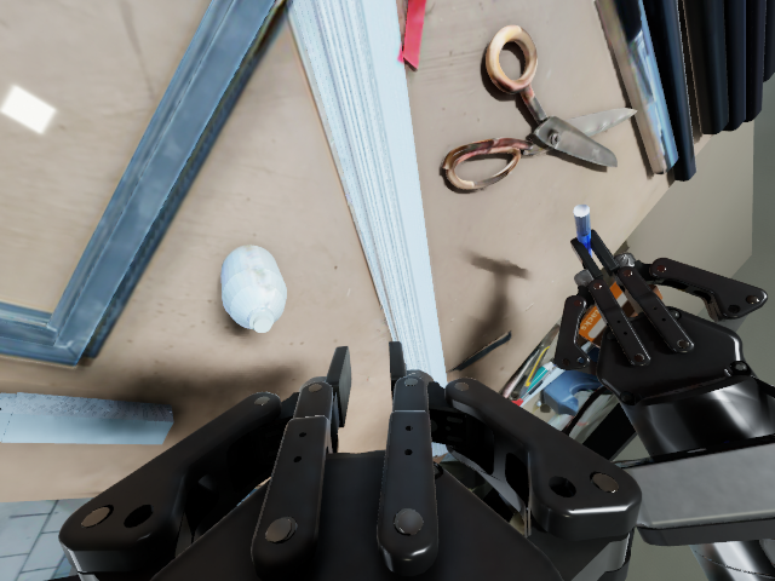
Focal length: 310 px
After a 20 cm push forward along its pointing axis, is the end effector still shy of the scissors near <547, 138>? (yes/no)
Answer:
no
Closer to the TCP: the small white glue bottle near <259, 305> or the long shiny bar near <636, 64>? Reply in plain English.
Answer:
Pretty sure it's the small white glue bottle.
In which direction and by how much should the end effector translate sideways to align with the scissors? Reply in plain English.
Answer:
Should be 15.3 cm right.
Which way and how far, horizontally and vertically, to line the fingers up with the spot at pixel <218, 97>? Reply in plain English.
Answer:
7.6 cm left and 13.3 cm up, then it's aligned.
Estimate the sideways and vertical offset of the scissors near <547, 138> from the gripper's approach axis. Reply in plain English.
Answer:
To line the gripper up with the scissors near <547, 138> in its own frame, it should move 15.3 cm right and 13.7 cm up.
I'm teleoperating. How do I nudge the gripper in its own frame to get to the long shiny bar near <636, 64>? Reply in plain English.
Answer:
The TCP reaches the long shiny bar near <636, 64> after a tool-frame translation of 23.2 cm right, 20.0 cm up and 16.4 cm forward.
